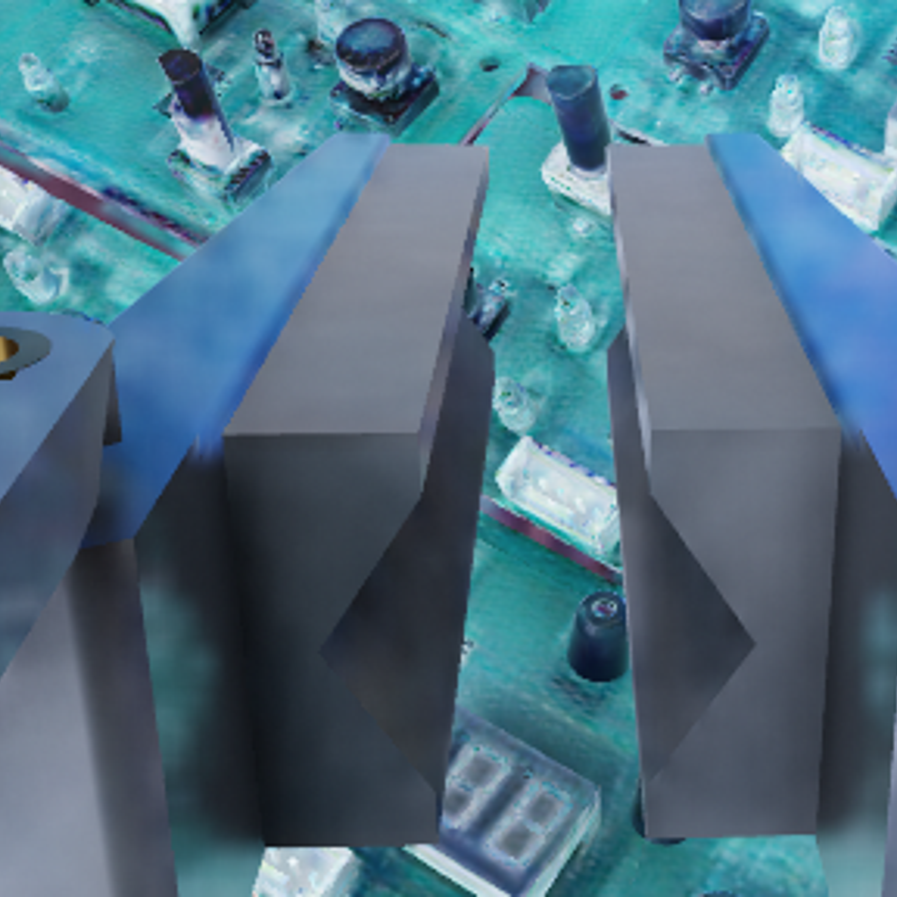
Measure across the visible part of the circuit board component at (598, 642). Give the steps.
Actual size ≈ 1.1 cm
Endpoints: (598, 591), (598, 682)
Apparent size = 682 - 591 = 91 px
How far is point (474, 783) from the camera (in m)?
0.150
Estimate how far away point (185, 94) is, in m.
0.181
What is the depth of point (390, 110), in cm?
20.6
